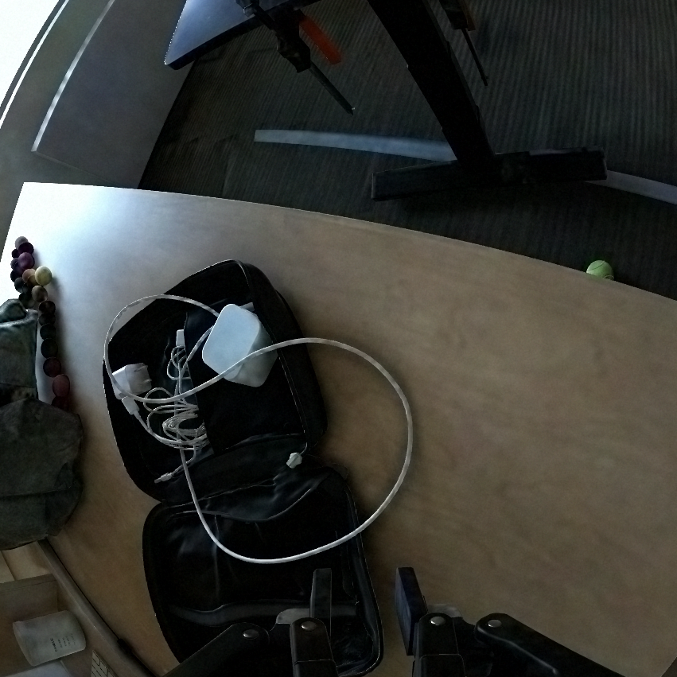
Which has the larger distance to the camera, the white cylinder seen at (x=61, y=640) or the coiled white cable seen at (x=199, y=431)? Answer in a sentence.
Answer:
Out of the white cylinder seen at (x=61, y=640) and the coiled white cable seen at (x=199, y=431), the one further from the camera is the white cylinder.
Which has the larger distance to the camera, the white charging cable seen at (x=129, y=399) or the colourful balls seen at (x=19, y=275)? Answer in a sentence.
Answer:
Out of the white charging cable seen at (x=129, y=399) and the colourful balls seen at (x=19, y=275), the one further from the camera is the colourful balls.
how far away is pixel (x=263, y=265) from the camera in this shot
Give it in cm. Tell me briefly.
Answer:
Pixel (x=263, y=265) lies at roughly 31 cm from the camera.
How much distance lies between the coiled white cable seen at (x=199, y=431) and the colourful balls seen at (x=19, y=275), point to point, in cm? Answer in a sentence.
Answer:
The coiled white cable seen at (x=199, y=431) and the colourful balls seen at (x=19, y=275) sit about 56 cm from each other.
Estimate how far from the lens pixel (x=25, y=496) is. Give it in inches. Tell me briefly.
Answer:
The z-distance from the camera to pixel (x=25, y=496) is 16 in.
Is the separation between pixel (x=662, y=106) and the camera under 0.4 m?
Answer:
no
